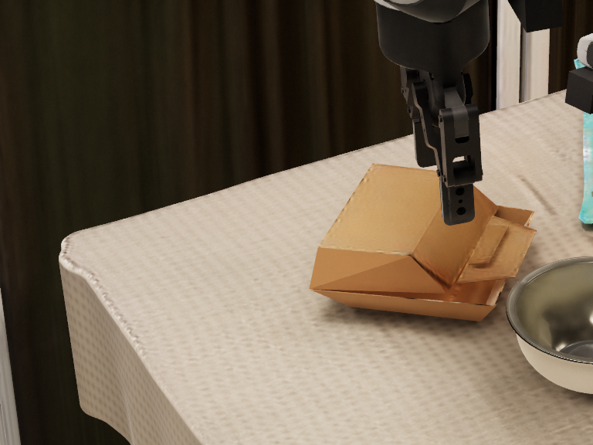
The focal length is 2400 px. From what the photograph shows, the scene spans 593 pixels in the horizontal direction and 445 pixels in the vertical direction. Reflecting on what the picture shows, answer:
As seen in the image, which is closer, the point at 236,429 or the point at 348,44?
the point at 236,429

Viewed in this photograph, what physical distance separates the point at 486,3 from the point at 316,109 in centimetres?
68.9

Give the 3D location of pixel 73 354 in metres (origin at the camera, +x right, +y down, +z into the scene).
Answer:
(-0.186, 0.111, 2.009)

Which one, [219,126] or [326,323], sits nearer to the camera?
[326,323]

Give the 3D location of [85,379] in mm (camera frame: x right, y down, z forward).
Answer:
(-177, 131, 2010)

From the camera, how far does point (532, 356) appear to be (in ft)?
5.762

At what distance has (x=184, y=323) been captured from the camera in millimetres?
1870

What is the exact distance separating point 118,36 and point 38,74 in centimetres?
7.9

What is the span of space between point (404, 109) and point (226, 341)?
0.538 metres

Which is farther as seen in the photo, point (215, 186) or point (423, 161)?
point (215, 186)

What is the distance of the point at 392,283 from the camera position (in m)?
1.830

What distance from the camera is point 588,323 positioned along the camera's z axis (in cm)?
183.4

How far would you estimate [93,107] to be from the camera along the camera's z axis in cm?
216.0

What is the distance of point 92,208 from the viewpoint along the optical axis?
2.216m

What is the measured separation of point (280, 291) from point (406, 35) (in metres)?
0.371

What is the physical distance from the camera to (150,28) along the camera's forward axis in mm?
2148

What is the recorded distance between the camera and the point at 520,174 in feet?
6.657
